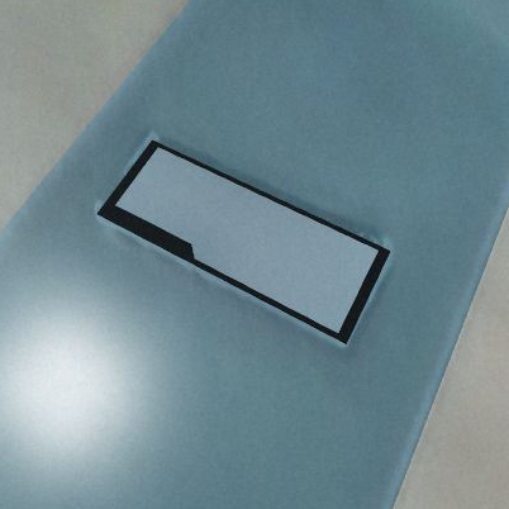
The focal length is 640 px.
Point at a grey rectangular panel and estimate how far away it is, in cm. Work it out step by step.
Pixel: (298, 251)
Edge pixels: (124, 176), (368, 297)
Size in pixels = sqrt((368 - 124)^2 + (297 - 176)^2) = 272 px
Real size ≈ 25.8 cm
Distance from the camera = focal length * real size / size in pixels = 640 * 25.8 / 272 = 60.7 cm
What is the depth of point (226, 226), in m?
0.606
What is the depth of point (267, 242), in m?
0.596
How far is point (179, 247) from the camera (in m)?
0.597
